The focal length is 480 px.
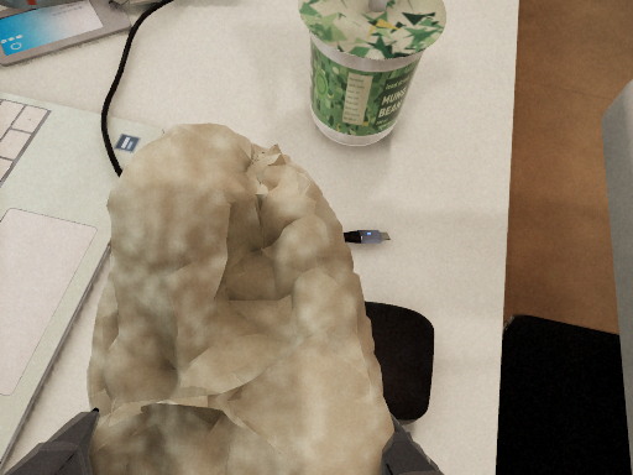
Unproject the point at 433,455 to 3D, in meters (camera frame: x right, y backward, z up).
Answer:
(0.066, -0.273, -0.123)

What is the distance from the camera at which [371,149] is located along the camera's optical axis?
38.1 cm

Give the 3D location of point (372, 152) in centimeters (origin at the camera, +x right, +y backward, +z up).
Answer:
(4.4, -37.9, 6.6)

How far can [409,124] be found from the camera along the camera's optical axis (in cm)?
39.6

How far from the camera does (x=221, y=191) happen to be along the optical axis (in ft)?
0.305

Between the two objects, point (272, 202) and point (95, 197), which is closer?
point (272, 202)

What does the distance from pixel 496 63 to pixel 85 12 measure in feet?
1.221

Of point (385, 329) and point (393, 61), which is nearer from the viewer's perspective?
point (385, 329)

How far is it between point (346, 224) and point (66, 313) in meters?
0.189

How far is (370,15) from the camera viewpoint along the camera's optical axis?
30.3 cm

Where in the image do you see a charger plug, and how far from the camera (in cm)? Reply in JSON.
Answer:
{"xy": [370, 234], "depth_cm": 33.1}

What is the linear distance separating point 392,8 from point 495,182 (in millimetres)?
151

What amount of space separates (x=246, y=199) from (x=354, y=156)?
0.286 metres

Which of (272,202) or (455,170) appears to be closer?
(272,202)

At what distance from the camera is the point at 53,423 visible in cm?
27.0

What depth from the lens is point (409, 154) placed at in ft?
1.248

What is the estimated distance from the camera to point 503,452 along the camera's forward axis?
2.204 feet

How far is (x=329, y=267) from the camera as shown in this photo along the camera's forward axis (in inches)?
4.33
